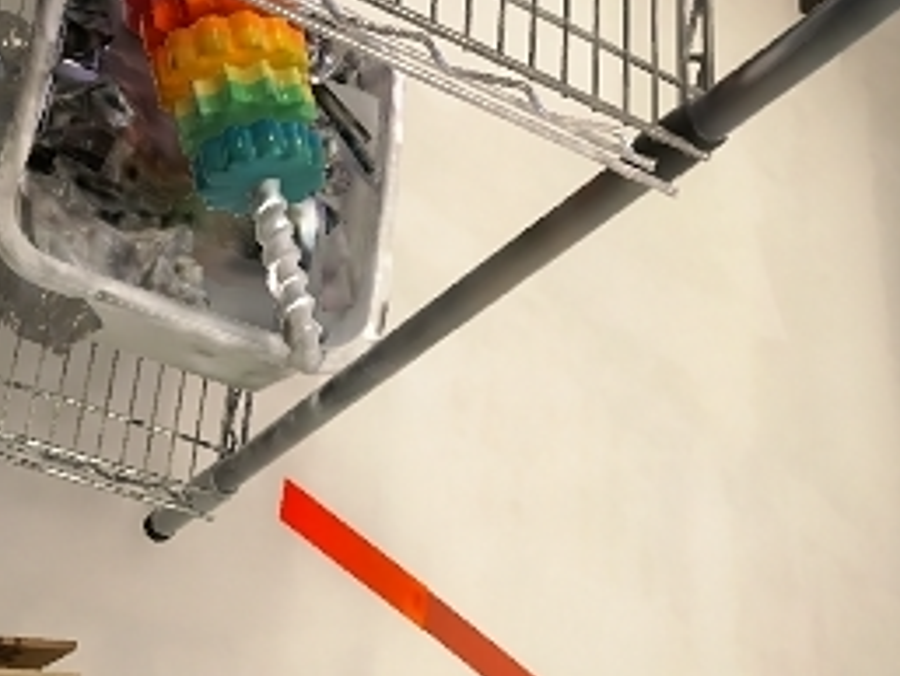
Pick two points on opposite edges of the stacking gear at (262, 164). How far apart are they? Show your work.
Actual size: about 10.0 cm
Edges: (192, 180), (321, 151)
Apparent size = sqrt((321 - 192)^2 + (180 - 151)^2) = 132 px
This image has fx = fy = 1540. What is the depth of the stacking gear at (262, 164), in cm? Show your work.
Distance = focal length * actual size / apparent size = 1540 * 10.0 / 132 = 116.7 cm
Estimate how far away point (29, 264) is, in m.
1.094
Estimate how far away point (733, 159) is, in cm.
204.0
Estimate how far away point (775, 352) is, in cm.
193.9
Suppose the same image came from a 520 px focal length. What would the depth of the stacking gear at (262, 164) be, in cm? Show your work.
Distance = focal length * actual size / apparent size = 520 * 10.0 / 132 = 39.4 cm
